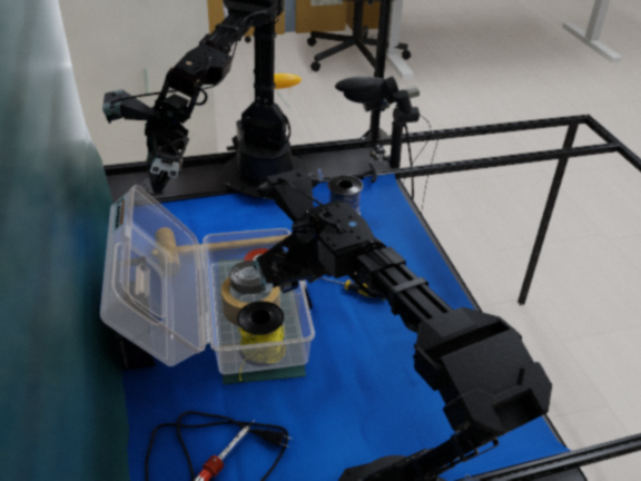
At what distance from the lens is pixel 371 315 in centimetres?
131.8

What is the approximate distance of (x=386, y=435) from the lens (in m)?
1.102

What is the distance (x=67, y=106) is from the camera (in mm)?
1313

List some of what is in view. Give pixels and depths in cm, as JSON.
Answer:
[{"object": "green cutting mat", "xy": [262, 375], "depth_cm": 119.1}, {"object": "clear tool box", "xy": [173, 297], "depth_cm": 128.5}, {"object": "soldering iron", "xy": [208, 469], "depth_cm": 102.2}]

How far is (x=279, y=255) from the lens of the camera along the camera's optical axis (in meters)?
0.970

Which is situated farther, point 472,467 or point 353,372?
point 353,372

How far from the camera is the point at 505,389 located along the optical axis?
616 millimetres

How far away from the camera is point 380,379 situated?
1.194 metres

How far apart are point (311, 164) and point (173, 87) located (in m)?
0.629

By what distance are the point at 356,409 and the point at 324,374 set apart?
0.301 ft

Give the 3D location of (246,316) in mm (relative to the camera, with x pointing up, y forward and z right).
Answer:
(-132, 1182, -128)

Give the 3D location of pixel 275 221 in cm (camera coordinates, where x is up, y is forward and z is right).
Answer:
(4.4, 154.9, -10.2)

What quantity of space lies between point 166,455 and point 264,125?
2.598 ft

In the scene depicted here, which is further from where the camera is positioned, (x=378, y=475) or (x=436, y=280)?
(x=436, y=280)

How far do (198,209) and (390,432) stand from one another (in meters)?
0.718

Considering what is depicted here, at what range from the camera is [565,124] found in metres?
1.953

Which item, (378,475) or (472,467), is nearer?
(378,475)

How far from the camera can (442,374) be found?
24.28 inches
